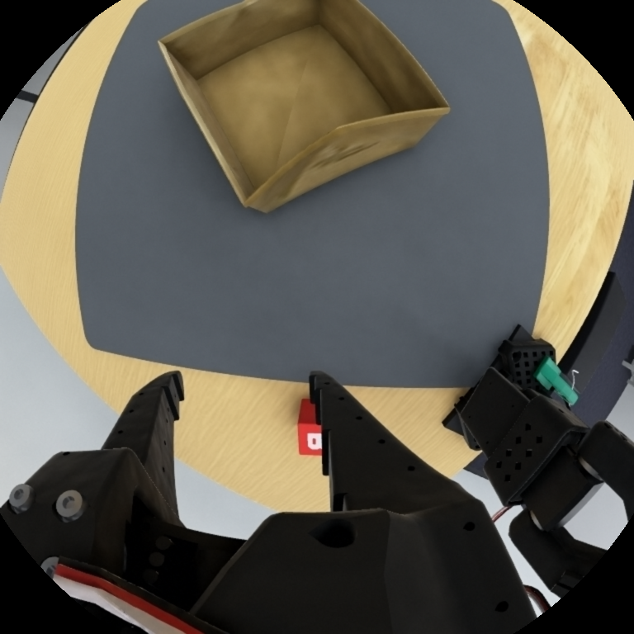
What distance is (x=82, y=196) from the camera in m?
0.14

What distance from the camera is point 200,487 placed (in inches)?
14.53

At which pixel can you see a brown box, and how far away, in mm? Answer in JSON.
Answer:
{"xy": [247, 59], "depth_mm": 110}

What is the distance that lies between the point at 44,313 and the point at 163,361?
0.19 m

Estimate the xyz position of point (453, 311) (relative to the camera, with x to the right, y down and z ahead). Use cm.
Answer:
(9.1, -0.4, 15.4)

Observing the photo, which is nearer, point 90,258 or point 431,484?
point 431,484

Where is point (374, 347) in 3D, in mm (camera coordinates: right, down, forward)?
(37, 20, 163)

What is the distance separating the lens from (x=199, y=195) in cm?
14.0

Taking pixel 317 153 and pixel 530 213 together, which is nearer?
pixel 317 153

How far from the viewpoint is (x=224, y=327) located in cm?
16.4

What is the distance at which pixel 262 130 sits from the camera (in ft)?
0.42

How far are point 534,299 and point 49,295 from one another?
457 millimetres

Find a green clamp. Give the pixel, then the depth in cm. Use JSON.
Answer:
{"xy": [550, 376], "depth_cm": 13.8}

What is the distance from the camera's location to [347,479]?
0.122 ft

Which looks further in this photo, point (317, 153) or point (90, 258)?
point (90, 258)

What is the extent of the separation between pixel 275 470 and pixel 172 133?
286 mm

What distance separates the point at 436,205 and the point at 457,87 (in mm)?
100

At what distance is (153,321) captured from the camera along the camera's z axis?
0.543 feet

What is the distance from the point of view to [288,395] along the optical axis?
17.9 centimetres
